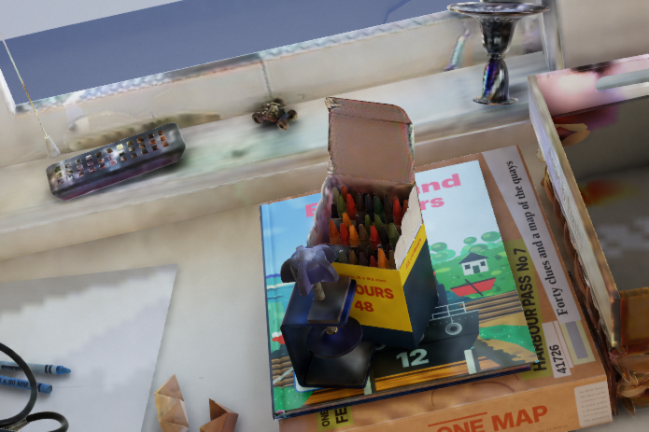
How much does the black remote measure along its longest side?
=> About 0.14 m
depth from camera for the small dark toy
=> About 1.27 m
